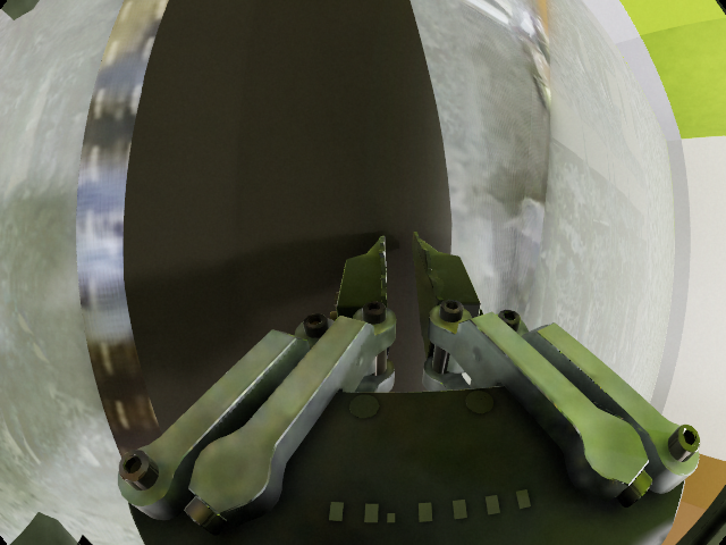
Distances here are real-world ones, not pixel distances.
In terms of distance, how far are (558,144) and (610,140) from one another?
22.5cm

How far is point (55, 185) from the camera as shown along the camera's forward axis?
3.37 inches

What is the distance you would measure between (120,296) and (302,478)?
119 mm

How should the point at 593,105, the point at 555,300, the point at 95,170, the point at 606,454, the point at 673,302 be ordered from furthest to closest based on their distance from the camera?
the point at 673,302, the point at 593,105, the point at 555,300, the point at 95,170, the point at 606,454

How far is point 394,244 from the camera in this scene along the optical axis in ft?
0.448

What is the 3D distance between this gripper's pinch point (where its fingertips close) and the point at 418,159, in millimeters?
39

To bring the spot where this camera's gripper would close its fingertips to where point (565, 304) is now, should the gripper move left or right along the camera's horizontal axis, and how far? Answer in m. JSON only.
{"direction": "right", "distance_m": 0.194}

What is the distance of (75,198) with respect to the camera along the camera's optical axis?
0.302 ft

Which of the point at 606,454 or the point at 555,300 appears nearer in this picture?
the point at 606,454

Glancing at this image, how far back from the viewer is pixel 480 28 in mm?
195

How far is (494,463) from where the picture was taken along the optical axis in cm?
3.6

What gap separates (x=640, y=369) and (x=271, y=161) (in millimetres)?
977

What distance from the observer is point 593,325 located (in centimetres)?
32.1

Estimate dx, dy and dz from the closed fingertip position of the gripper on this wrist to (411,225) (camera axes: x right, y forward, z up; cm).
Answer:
(0.6, 0.4, 0.6)

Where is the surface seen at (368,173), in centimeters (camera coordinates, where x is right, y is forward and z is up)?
(0.2, 13.2, 4.4)

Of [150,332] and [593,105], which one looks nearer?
[150,332]

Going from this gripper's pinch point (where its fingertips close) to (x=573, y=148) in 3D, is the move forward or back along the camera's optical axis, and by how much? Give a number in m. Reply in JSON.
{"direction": "forward", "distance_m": 0.136}

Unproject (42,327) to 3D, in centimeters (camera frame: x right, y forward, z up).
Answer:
(-14.9, 8.6, -2.6)

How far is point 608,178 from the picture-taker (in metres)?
0.330

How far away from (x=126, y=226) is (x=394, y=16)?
0.554 feet

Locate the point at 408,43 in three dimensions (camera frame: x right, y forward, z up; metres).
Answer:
(0.024, 0.130, 0.120)

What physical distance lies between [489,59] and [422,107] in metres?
0.141

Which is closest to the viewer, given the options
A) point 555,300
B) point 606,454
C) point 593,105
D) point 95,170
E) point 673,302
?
point 606,454

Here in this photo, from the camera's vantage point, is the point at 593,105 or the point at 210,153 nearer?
the point at 210,153

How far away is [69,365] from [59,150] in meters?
0.100

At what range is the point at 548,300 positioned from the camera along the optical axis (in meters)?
0.251

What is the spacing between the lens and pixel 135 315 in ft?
0.353
